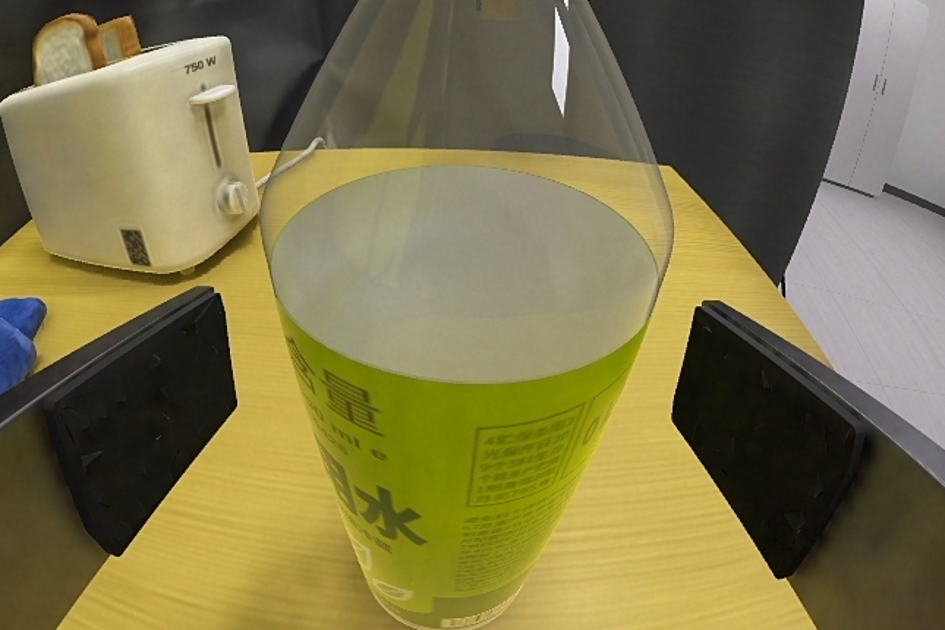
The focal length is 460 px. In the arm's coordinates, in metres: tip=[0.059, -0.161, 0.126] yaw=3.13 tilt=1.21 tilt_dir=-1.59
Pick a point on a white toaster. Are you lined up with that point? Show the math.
White toaster: pixel (126, 170)
Going straight down, the gripper lands at: (442, 580)
Offset right in the image ≈ -0.220 m
Offset up in the image ≈ 0.185 m
Image right, in the arm's axes = (cos(yaw), sin(yaw)) = (cos(3.13), sin(3.13)) = (-1.000, 0.012)
Image up, in the arm's axes = (-sin(yaw), cos(yaw)) = (-0.012, -1.000)
Move = offset right × image right + offset up × image up = -0.220 × (-1.000, 0.012) + 0.185 × (-0.012, -1.000) = (0.218, -0.188) m
Target = tip + move = (0.059, -0.161) + (0.218, -0.188) = (0.277, -0.349) m
Distance to move = √(0.218² + (-0.188)²) = 0.288 m
Lined up (within 0.02 m)? 0.288 ≥ 0.02, so no
